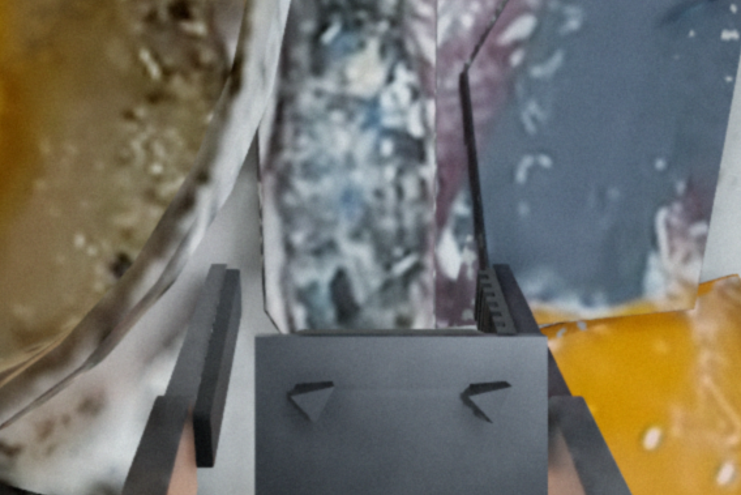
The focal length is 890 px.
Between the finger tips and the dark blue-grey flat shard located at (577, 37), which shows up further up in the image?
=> the dark blue-grey flat shard located at (577, 37)
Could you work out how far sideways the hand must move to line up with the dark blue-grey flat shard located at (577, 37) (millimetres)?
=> 54 mm right
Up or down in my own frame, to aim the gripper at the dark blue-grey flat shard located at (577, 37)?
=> up
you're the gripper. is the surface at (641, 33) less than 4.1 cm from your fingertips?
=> no
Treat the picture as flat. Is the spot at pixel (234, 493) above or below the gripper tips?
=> below
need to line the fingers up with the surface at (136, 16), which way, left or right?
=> left
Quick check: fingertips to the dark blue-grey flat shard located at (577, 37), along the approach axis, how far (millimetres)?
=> 41 mm
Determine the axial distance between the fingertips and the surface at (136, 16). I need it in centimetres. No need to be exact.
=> 3 cm
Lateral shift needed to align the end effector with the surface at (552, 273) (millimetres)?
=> 47 mm right
